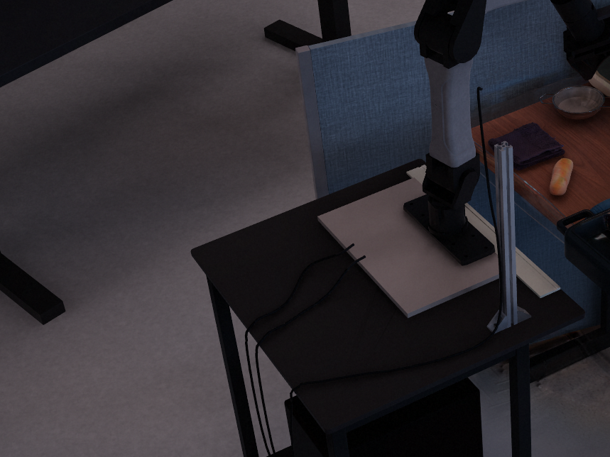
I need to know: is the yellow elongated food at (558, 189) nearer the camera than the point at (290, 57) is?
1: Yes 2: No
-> 1: Yes
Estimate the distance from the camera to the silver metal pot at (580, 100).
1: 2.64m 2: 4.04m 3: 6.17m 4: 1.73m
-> 1: 2.64m
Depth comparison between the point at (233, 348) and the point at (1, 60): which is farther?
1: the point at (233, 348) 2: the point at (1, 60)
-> 2: the point at (1, 60)
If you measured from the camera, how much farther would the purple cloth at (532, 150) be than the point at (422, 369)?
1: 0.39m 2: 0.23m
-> 1: 0.39m
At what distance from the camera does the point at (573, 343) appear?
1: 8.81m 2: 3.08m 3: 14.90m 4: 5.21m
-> 2: 3.08m
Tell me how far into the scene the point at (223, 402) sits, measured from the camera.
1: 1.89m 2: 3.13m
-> 2: 3.13m
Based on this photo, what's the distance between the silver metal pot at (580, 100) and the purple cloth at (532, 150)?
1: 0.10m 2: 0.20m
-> 2: 0.20m
